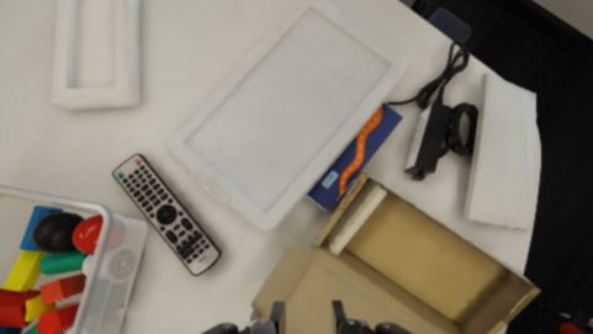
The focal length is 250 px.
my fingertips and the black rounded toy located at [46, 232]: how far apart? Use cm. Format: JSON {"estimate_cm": 37.2}
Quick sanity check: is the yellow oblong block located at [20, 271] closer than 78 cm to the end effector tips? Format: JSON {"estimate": true}
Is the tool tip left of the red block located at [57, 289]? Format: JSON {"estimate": false}
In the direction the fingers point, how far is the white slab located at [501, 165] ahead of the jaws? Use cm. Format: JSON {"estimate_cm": 19.6}
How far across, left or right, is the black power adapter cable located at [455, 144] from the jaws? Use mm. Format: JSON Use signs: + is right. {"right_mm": 216}
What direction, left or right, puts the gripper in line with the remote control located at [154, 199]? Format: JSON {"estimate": "left"}
